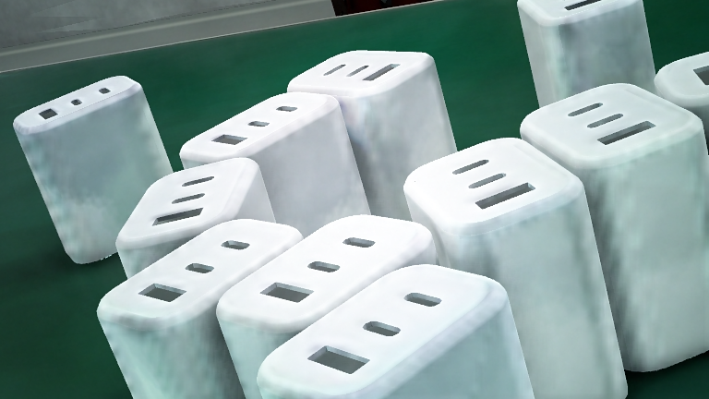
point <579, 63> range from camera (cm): 35
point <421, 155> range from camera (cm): 35
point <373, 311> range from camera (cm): 22
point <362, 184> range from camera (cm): 35
